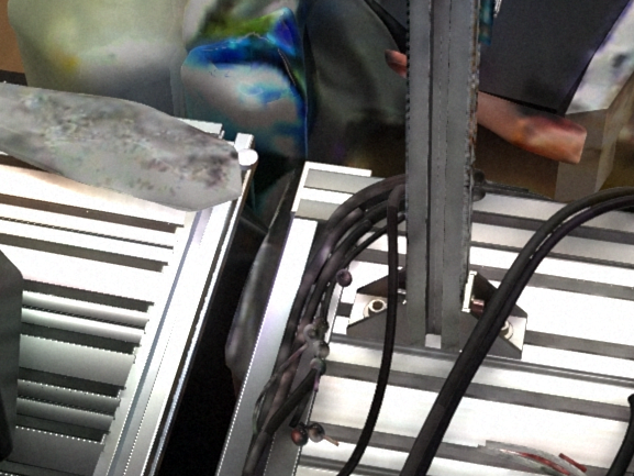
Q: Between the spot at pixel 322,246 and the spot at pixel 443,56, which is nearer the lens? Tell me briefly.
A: Looks like the spot at pixel 443,56.
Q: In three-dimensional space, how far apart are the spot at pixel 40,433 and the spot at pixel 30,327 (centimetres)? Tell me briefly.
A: Roughly 7.6cm.
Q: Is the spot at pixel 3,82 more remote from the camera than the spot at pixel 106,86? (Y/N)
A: N.
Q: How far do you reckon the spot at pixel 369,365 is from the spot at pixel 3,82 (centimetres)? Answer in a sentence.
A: My estimate is 34.0cm.
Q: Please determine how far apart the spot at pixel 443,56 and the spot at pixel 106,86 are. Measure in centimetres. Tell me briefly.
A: approx 67.5cm
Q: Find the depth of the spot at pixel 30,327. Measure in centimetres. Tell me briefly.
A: Roughly 105.7cm from the viewpoint.
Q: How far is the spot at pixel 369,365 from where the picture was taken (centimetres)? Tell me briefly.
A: 97.7cm.
